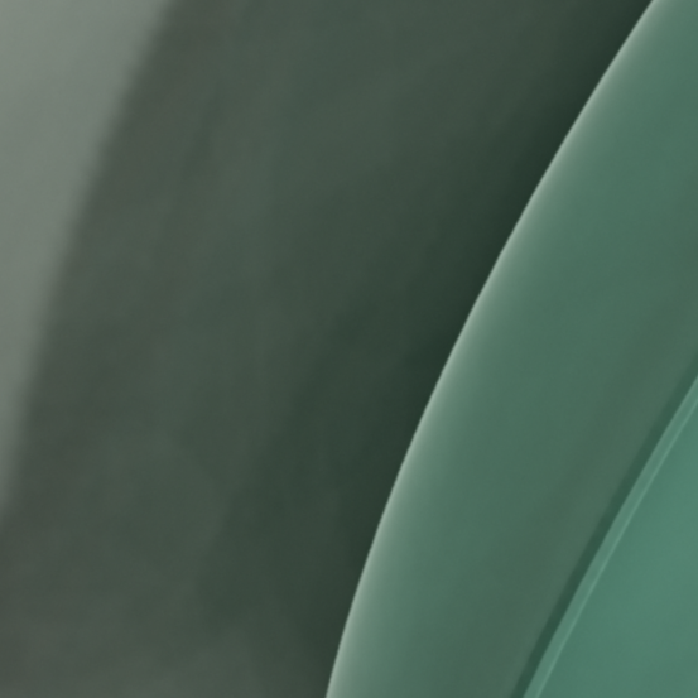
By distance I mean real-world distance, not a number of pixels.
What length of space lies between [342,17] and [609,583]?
0.151 feet

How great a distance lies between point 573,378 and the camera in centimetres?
7.5

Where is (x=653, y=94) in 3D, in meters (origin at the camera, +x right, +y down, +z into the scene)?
(0.014, -0.012, 0.076)

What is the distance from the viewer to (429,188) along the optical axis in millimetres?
114

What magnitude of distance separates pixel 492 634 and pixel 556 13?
51 mm

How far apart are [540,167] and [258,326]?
0.085 ft

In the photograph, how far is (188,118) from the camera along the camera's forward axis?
0.096 m

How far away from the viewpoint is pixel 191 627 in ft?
0.414

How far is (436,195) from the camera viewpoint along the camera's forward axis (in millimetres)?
115

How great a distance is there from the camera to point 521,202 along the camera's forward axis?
0.122m

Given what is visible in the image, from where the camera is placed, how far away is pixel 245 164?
0.331ft

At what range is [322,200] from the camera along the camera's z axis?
107 millimetres

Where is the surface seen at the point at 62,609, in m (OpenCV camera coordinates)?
(-0.020, 0.018, 0.115)

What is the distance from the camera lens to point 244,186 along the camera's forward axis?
0.102 metres

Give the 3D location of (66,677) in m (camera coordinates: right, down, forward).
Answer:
(-0.021, 0.024, 0.120)
